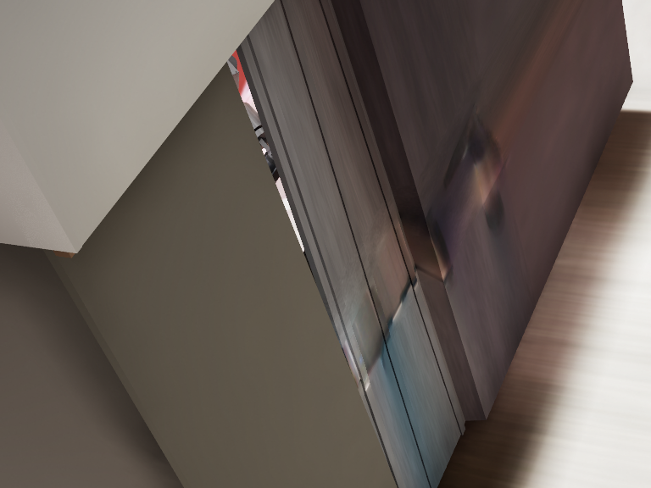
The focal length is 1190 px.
The estimated depth of pixel 169,43 from the camera is 2.58 m.
From the viewpoint of this photo, pixel 73,380 is 2.79 m away.
Looking through the camera, pixel 75,369 is about 2.75 m away.
In terms of distance to the camera, between pixel 382,457 and pixel 235,307 the larger belongs to pixel 382,457.
The Euclidean distance from pixel 382,457 to pixel 169,43 measures 1.84 m.
